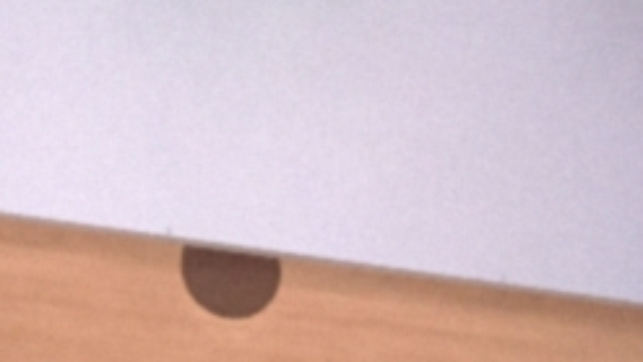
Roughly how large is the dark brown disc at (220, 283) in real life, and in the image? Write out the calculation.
True span ≈ 5.5 cm
Opposite edges: (182, 278), (276, 291)
Apparent span = √((276 - 182)² + (291 - 278)²) = 95 px
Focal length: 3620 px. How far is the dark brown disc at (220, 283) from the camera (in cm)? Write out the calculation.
Distance from the camera = focal length × true span / apparent span = 3620 × 5.5 / 95 = 209.6 cm
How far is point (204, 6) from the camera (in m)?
2.039
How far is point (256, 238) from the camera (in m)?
2.012
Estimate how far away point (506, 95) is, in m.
2.083
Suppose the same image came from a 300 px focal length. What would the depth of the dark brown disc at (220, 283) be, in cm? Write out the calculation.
Distance from the camera = focal length × true span / apparent span = 300 × 5.5 / 95 = 17.4 cm
